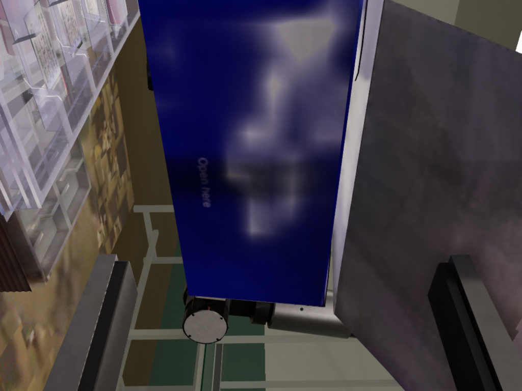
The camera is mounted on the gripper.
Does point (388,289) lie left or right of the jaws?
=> Right, as far as I can tell.
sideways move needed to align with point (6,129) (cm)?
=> From here, 17.5 cm left.
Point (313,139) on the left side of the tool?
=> No
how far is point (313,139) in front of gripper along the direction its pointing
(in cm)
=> Approximately 4.5 cm.
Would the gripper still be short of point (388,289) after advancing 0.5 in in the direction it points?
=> Yes
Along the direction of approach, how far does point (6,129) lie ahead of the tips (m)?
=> Something like 0.200 m.
